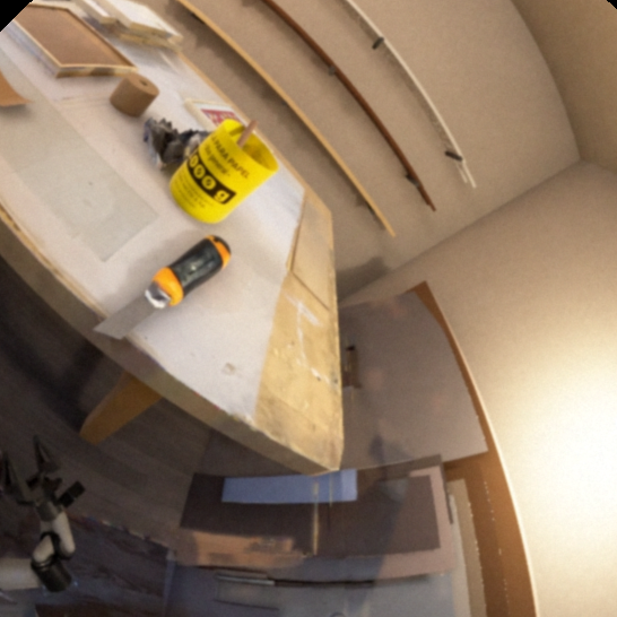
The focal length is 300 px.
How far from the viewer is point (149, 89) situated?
32.2cm

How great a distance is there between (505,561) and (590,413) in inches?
27.32

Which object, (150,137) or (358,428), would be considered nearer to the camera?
(150,137)

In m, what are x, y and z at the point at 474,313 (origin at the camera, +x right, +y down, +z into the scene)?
(0.955, 0.020, 1.543)

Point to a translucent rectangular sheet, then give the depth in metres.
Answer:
(42, 137), 0.186 metres

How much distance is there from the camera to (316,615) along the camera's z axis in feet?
1.72

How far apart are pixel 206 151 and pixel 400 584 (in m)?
1.05

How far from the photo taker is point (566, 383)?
0.91 metres

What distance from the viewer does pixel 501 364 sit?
4.015 ft

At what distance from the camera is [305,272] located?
566 mm

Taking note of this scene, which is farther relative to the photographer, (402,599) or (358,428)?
(358,428)

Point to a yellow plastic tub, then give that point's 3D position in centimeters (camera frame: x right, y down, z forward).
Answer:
(210, 164), at (-11.5, -16.9, 30.9)

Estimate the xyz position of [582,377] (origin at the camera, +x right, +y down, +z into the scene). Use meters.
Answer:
(1.171, 0.280, 0.867)

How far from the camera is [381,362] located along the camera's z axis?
128.6cm

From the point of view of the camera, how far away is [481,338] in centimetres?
140.1

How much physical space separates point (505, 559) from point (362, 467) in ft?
1.94

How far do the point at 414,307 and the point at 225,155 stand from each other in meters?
1.39

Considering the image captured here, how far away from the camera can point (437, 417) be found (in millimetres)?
959

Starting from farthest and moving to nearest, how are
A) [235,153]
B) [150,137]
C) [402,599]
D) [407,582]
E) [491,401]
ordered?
1. [491,401]
2. [407,582]
3. [402,599]
4. [150,137]
5. [235,153]
